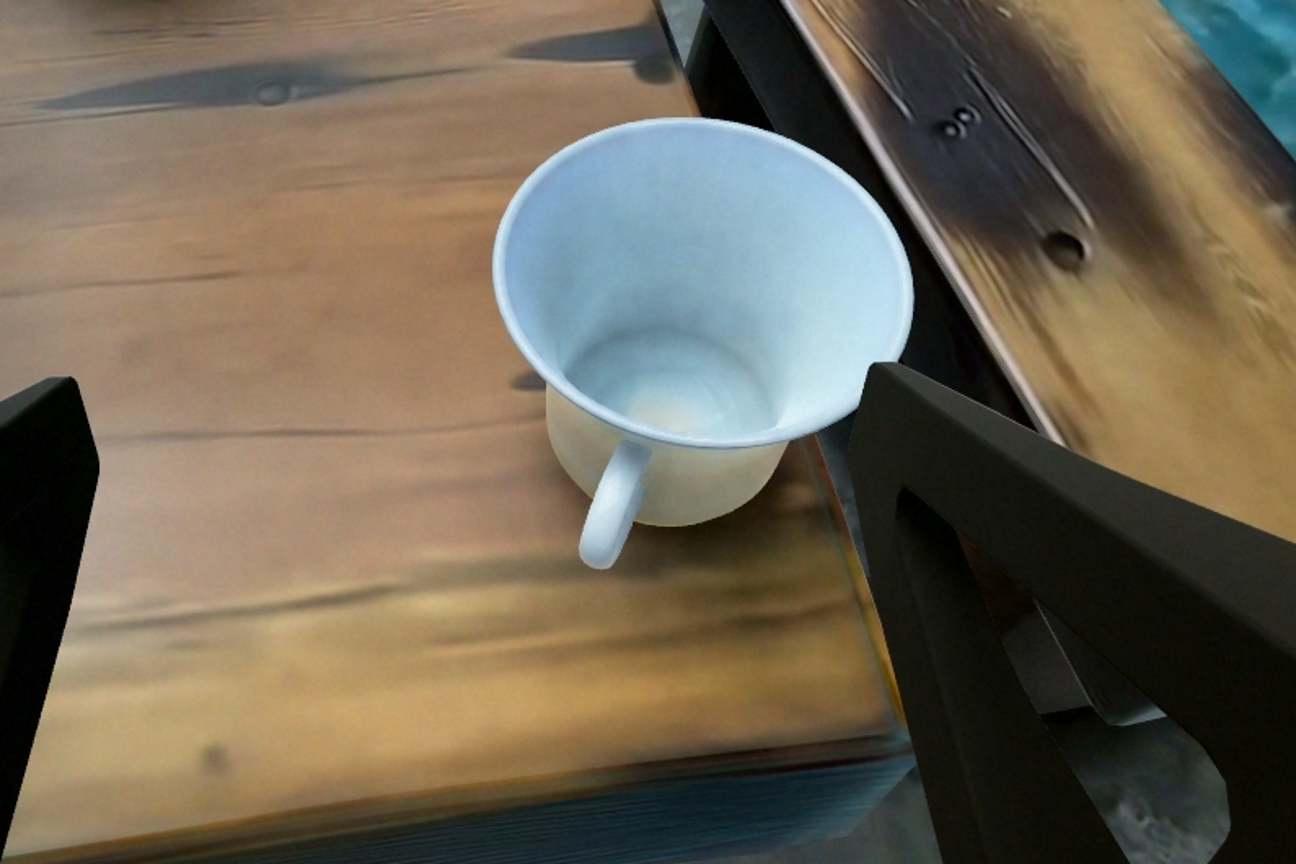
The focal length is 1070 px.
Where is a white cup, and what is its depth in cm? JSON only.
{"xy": [773, 333], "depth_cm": 26.8}
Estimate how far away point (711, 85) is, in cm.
105.7
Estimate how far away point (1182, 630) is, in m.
0.068
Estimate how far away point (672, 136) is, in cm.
25.2
